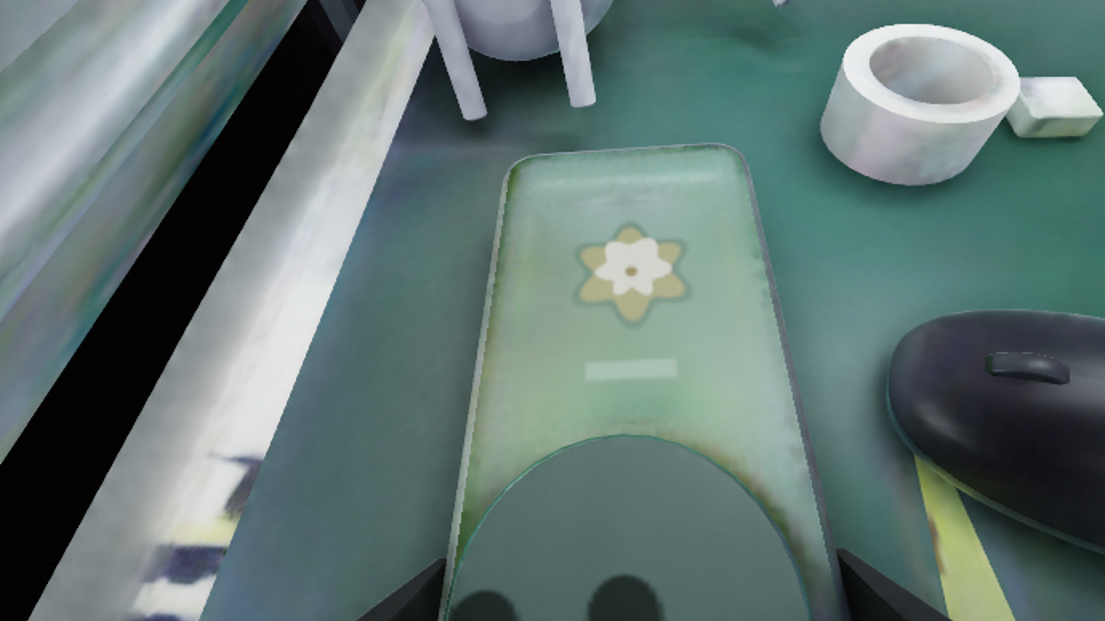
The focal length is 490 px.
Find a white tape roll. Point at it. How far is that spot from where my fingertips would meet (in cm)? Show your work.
Where the fingertips would meet: pixel (639, 577), depth ≈ 9.9 cm
White tape roll: pixel (921, 96), depth ≈ 19.1 cm
Ahead = object depth − fingertip depth = 19.1 − 9.9 = 9.2 cm
Right of the fingertips ≈ 11.5 cm
Down from the fingertips ≈ -13.9 cm
Straight-line distance = √(ahead² + right² + down²) = √(9.2² + 11.5² + (-13.9)²) = 20.3 cm
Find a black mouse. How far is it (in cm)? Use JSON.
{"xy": [1062, 456], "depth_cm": 10.2}
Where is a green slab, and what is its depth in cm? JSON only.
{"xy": [668, 533], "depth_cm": 9.1}
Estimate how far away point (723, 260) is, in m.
0.13
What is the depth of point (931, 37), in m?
0.17
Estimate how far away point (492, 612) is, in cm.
8.7
